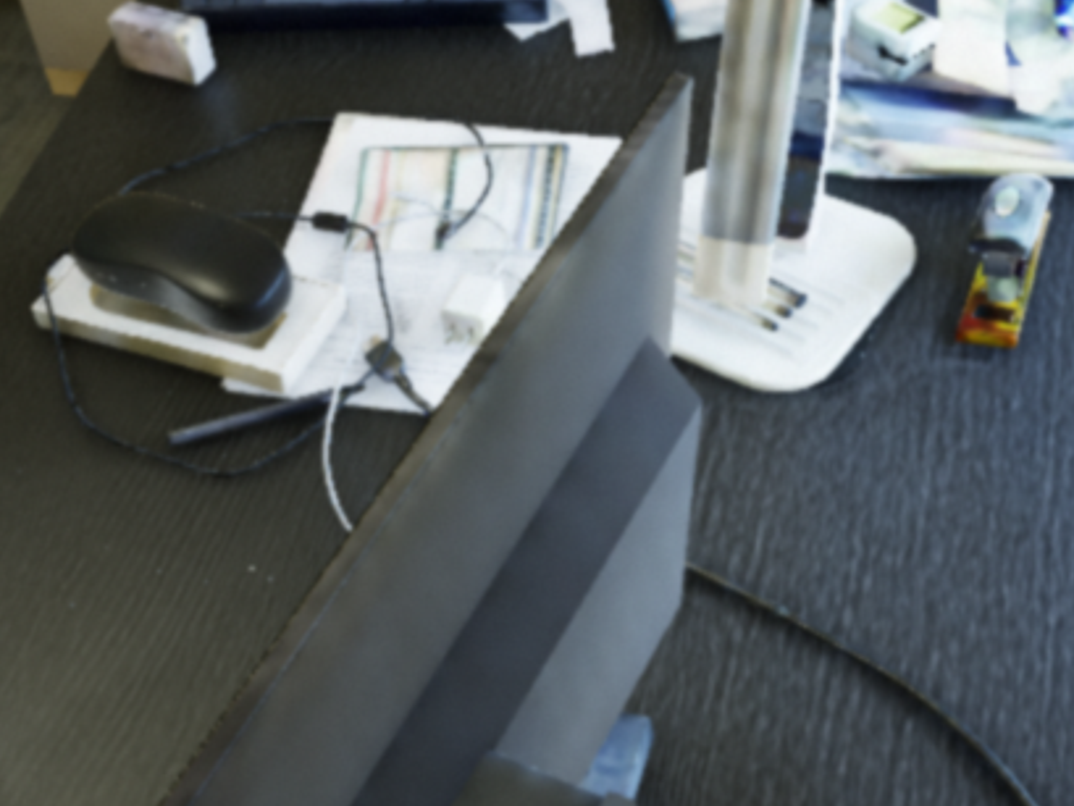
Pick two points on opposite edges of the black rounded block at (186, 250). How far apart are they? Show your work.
Physical size ≈ 7.4 cm
Opposite edges: (166, 306), (203, 207)
Size in pixels = √((203 − 166)² + (306 − 207)²) = 106 px
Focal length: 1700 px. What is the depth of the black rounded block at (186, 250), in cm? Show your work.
Depth = focal length × physical size ÷ size in pixels = 1700 × 7.4 ÷ 106 = 118.7 cm
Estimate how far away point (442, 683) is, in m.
0.62
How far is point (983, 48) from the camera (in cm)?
115.0
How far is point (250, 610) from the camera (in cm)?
101.9
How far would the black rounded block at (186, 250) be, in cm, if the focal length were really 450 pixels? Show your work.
Depth = focal length × physical size ÷ size in pixels = 450 × 7.4 ÷ 106 = 31.4 cm
